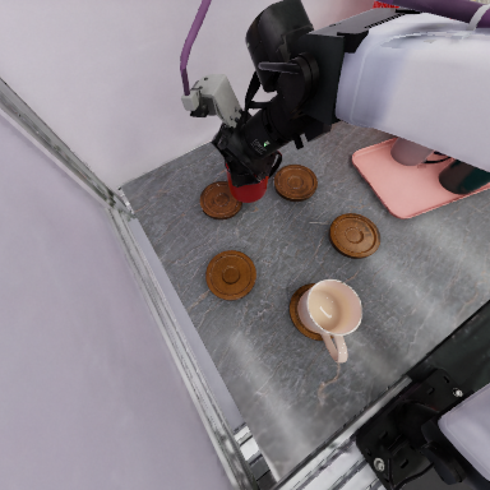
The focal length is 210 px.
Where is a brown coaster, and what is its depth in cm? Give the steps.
Location: (294, 185)
Endpoints: (273, 183), (317, 183)
Size in pixels = 317 - 273 = 44 px
Real size ~ 11.0 cm
Depth = focal length * real size / size in pixels = 210 * 11.0 / 44 = 52.5 cm
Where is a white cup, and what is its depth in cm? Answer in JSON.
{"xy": [331, 317], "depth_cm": 41.9}
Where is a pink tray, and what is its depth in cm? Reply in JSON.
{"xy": [382, 176], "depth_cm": 55.0}
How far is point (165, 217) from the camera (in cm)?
54.0
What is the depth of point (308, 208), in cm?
53.0
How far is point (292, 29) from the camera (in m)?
0.21
